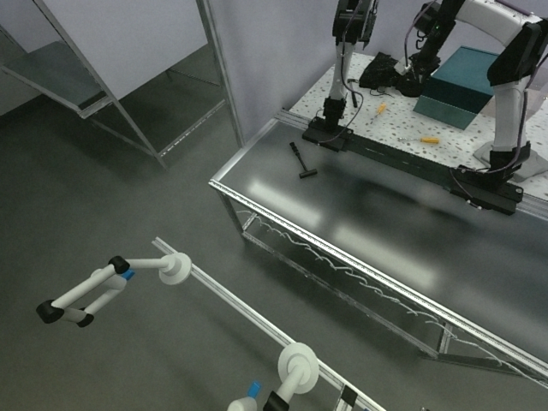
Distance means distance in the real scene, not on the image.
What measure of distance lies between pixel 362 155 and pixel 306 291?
915 millimetres

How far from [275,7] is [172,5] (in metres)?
1.152

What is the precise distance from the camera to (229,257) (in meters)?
1.521

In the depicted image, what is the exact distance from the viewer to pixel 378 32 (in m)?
1.234

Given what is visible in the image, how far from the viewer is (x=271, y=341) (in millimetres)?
1238

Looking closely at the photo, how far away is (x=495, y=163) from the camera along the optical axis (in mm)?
667

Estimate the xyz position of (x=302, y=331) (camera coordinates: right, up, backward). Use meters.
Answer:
(0.170, -0.747, -1.250)

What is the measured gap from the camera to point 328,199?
0.792 metres

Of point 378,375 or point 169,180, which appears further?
point 169,180

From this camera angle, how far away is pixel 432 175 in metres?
0.814

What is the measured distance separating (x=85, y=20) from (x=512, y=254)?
6.948ft

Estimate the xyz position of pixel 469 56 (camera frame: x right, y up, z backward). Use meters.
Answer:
(0.865, 0.657, -0.934)

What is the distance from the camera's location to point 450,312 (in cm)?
57.8

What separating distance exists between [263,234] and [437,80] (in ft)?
4.185

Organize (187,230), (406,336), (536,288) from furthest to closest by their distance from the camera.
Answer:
(187,230)
(406,336)
(536,288)

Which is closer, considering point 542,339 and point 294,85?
point 542,339

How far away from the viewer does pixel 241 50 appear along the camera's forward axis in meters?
0.721
